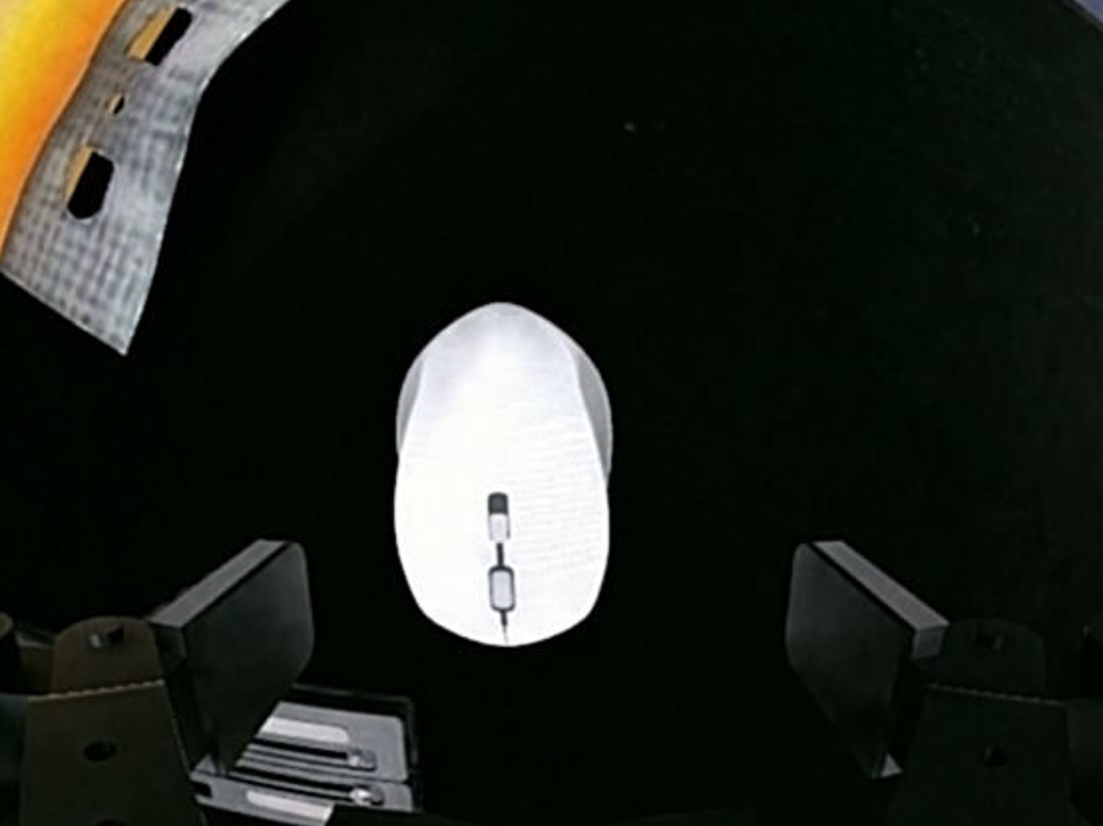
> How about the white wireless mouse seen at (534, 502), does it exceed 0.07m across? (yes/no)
No.
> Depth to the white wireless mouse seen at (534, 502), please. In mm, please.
165mm.
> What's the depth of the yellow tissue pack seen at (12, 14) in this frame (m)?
0.113m.
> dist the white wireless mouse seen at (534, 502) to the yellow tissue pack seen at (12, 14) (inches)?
7.8in.
